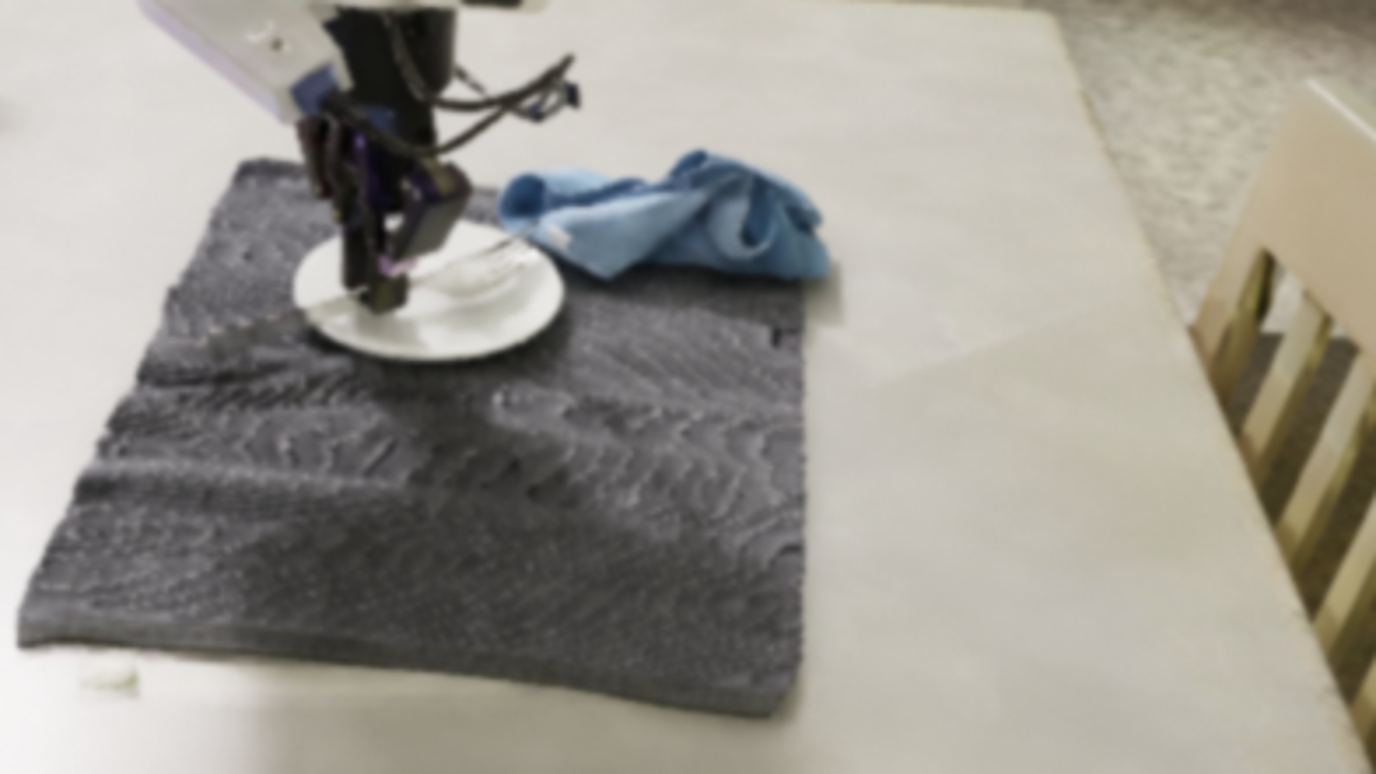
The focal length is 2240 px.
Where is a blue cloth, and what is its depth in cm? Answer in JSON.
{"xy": [730, 229], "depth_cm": 121.2}
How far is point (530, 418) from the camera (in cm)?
109.6
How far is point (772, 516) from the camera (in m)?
1.041
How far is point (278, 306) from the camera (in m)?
1.168
